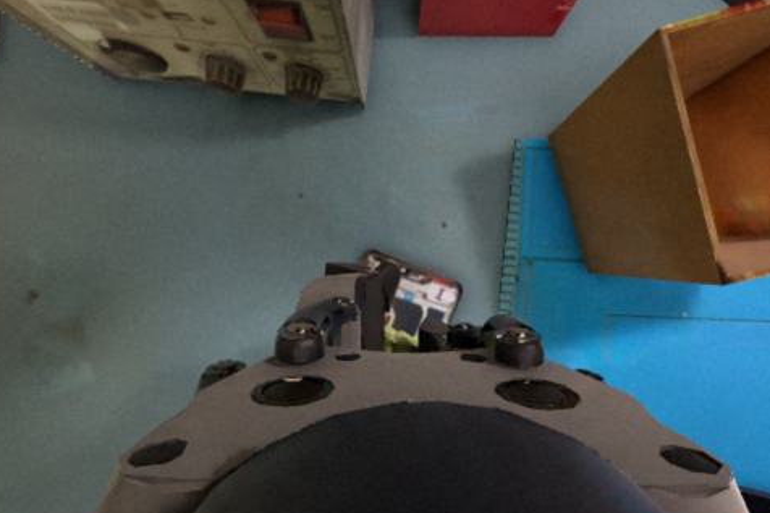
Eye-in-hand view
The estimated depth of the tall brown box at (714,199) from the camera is 0.275 metres.
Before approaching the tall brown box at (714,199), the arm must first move 0.224 metres to the right and 0.067 metres up.
